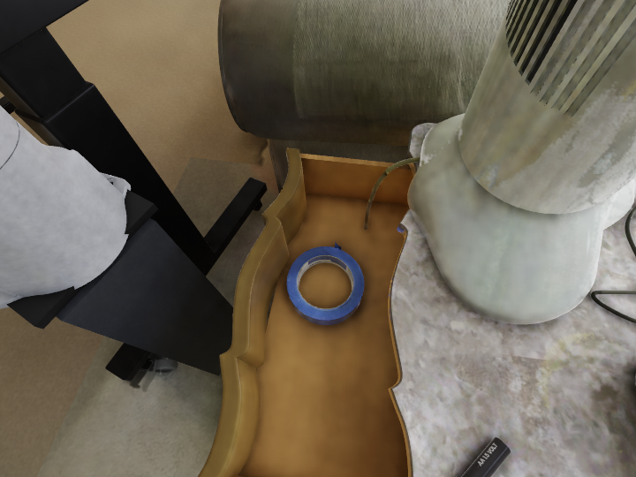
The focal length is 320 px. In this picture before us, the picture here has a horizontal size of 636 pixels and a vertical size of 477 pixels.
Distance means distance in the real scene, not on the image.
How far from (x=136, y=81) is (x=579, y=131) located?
166.6cm

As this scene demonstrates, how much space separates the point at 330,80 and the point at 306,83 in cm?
3.6

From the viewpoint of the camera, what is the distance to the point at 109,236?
0.356 meters

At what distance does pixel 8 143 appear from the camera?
9.96 inches

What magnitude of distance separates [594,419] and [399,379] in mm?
166

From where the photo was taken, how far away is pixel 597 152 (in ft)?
0.680

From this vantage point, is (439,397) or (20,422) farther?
(20,422)

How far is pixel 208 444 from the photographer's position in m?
0.755

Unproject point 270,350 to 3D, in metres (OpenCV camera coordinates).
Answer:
(-0.063, 0.147, 0.429)

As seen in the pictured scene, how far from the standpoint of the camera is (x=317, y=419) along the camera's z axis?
39.0 centimetres

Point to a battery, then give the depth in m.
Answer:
(488, 461), 0.259 m

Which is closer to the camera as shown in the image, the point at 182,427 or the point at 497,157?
the point at 497,157

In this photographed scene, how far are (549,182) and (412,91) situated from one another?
0.256 meters

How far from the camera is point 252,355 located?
36.0 centimetres

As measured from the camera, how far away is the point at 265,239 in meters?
0.400

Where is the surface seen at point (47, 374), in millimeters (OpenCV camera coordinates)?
(-701, 349, 840)

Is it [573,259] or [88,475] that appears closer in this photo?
[573,259]

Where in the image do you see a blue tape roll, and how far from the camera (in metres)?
(352, 302), 0.430 metres

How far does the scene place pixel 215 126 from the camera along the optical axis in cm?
125.6
